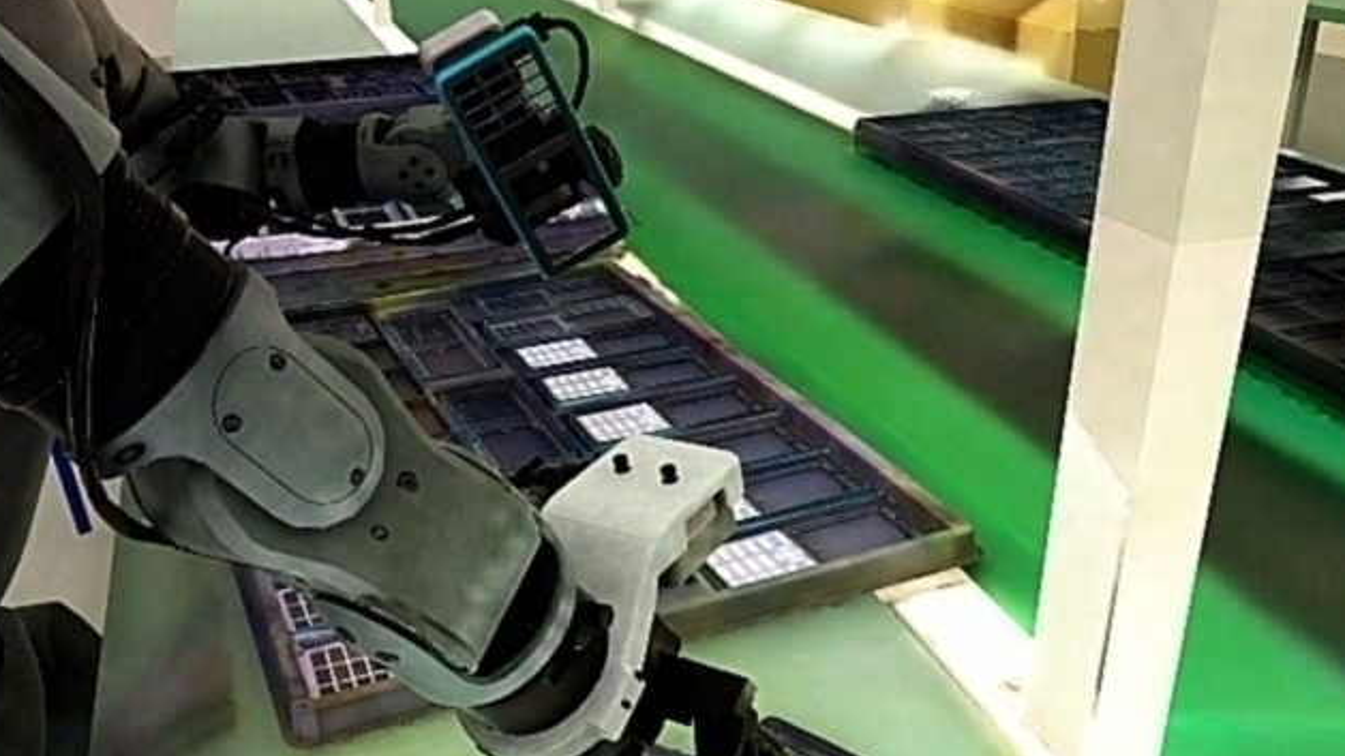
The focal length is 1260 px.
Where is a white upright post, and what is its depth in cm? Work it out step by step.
Pixel: (1149, 356)
Edges: (1053, 492), (1207, 514)
Size in pixels = √((1207 - 1053)² + (514 - 492)²) = 156 px
Actual size ≈ 5.9 cm
Distance from the camera = focal length × actual size / size in pixels = 1260 × 5.9 / 156 = 47.7 cm
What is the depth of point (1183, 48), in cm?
42.8
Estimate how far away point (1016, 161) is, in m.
1.447
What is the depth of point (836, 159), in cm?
156.2
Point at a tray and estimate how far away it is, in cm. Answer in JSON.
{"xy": [371, 270], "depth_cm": 109.5}
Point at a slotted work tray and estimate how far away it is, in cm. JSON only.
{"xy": [872, 538], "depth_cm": 71.7}
